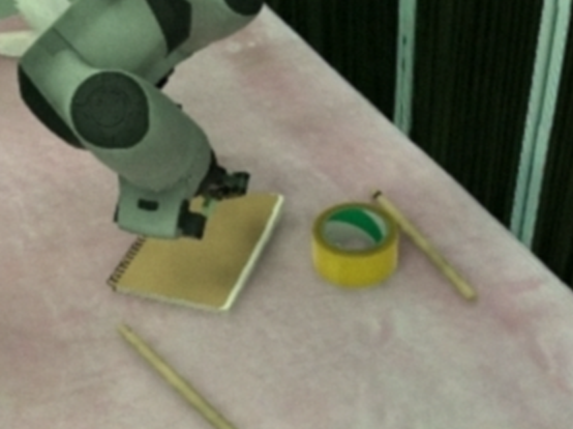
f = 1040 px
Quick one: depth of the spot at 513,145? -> 6.1 ft
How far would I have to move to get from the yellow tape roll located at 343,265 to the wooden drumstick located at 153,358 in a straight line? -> 0.8 ft
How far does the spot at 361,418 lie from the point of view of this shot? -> 3.5 ft
